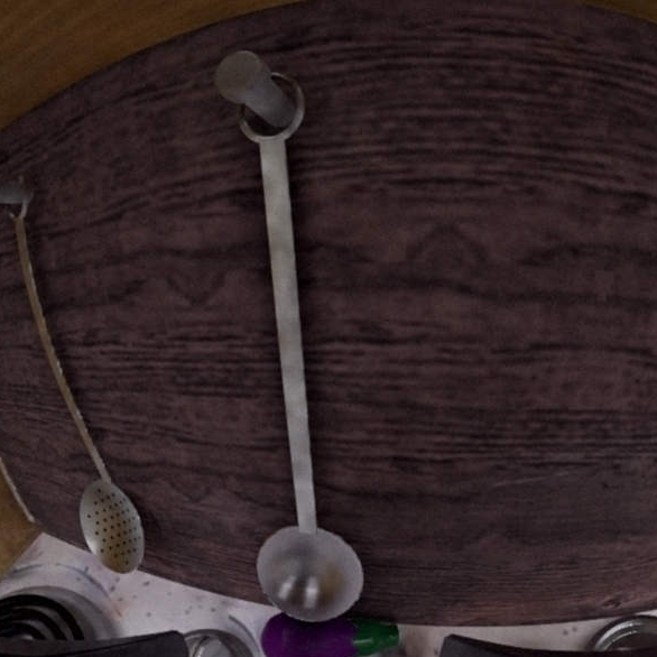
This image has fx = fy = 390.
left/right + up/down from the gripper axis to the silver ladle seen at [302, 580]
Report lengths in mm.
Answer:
The alignment correction needed for the silver ladle seen at [302, 580] in the gripper frame is 7 mm to the left and 28 mm down.
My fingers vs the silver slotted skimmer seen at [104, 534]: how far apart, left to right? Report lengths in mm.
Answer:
Roughly 124 mm to the left.
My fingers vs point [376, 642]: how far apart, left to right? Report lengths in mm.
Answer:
Roughly 28 mm to the right.
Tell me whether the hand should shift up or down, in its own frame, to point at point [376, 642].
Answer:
In the tool frame, the vertical direction toward point [376, 642] is down.
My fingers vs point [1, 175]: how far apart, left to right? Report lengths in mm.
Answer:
Roughly 147 mm to the left.
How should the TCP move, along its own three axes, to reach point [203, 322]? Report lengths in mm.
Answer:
The TCP reaches point [203, 322] after a tool-frame translation of 38 mm to the left, 85 mm up and 59 mm forward.
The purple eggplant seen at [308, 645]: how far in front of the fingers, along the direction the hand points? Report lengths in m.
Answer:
Approximately 0.048 m.
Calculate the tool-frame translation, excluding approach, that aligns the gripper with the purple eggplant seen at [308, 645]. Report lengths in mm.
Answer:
It's 4 mm to the left and 58 mm down.
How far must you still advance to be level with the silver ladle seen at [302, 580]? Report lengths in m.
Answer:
Something like 0.063 m.
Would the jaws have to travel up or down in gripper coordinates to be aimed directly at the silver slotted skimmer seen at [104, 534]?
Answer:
In the gripper frame, pointing straight at the silver slotted skimmer seen at [104, 534] requires the gripper to move down.
